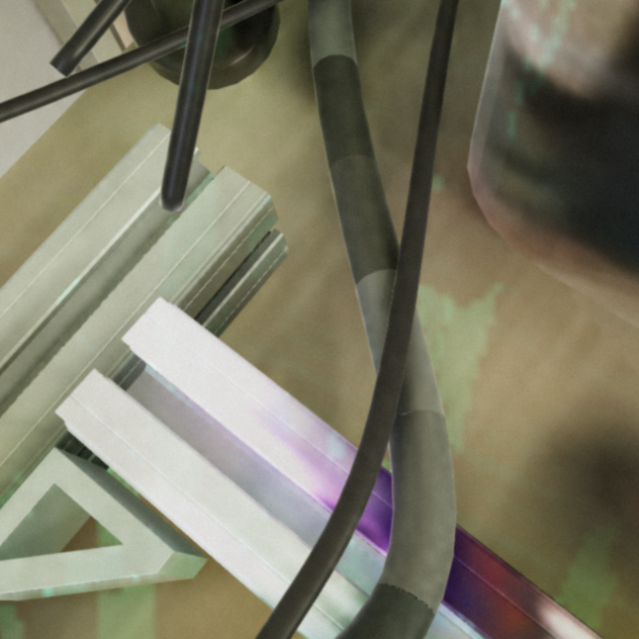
What's the distance from my viewpoint to the surface at (386, 622)?
A. 2 inches
B. 6 inches
C. 10 inches
D. 3 inches
Answer: B. 6 inches
In terms of distance from the camera, by what margin does the surface at (20, 520) exceed the surface at (332, 519)?
A. 2 inches
B. 1 inch
Answer: B. 1 inch
Relative to the camera, is the surface at (20, 563) farther off than the surface at (189, 12)?
A. Yes
B. No
Answer: B. No
From where this photo was taken, how far away is the surface at (70, 502)?
A. 8 inches
B. 5 inches
Answer: A. 8 inches
Could you tell me how far apart the surface at (189, 12) and the surface at (20, 520) really are?
A. 2 inches
B. 4 inches
C. 1 inch
D. 6 inches
Answer: D. 6 inches
Next, the distance between the surface at (386, 622) and the surface at (353, 274).
A. 5 inches
B. 2 inches
C. 3 inches
Answer: C. 3 inches
i need the depth for the surface at (353, 274)
A. 24 inches
B. 4 inches
C. 8 inches
D. 14 inches
Answer: C. 8 inches
How long would a straight line from the surface at (332, 519) to the surface at (70, 502) be?
A. 3 inches
B. 2 inches
Answer: A. 3 inches
